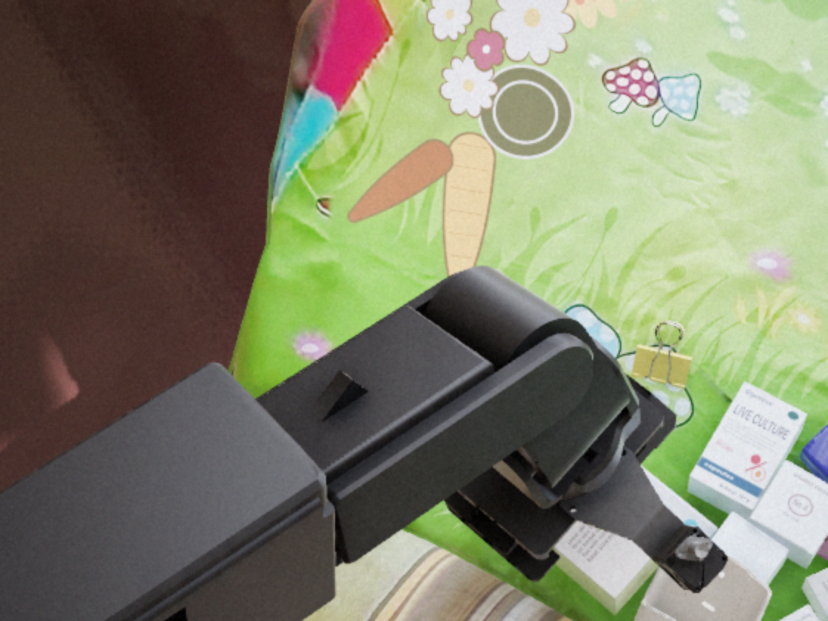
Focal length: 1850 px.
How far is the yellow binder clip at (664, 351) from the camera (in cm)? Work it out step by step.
Actual size: about 3.3 cm
Edge pixels: (637, 345), (692, 358)
Size in the image = sqrt((692 - 637)^2 + (358 - 345)^2) = 57 px
Distance from the camera = focal length * actual size / size in the image = 1850 * 3.3 / 57 = 107.1 cm
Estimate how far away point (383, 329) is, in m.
0.84
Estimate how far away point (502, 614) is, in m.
1.05
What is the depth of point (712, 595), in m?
1.04
